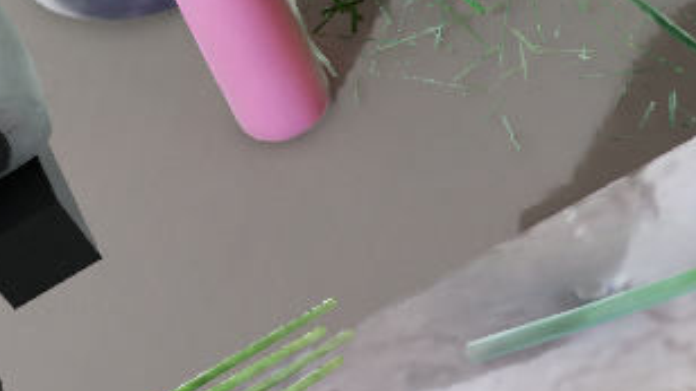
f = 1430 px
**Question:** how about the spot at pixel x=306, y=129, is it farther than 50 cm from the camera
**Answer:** yes

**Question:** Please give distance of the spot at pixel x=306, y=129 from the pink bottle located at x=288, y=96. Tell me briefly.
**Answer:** Straight-line distance, the spot at pixel x=306, y=129 to the pink bottle located at x=288, y=96: 4.0 cm.

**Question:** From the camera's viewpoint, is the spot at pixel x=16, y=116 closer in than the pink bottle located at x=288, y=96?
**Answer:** yes

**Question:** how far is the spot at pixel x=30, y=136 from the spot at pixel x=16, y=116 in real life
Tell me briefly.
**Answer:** Going straight from the spot at pixel x=16, y=116 to the spot at pixel x=30, y=136 covers 0.8 cm.

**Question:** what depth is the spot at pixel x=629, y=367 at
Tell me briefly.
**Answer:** Looking through the camera, the spot at pixel x=629, y=367 is about 51.4 cm away.

